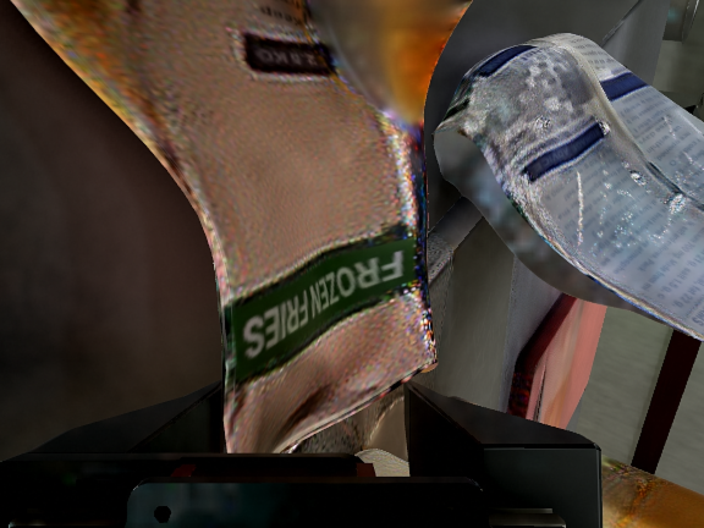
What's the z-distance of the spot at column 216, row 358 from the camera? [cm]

It's 21.4 cm away.

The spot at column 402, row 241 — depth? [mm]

Roughly 241 mm.

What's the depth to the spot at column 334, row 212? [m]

0.212 m, roughly.

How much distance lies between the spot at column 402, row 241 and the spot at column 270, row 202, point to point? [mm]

Roughly 80 mm in a straight line.

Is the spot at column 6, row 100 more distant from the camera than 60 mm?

yep

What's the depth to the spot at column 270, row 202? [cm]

It's about 17.4 cm away.

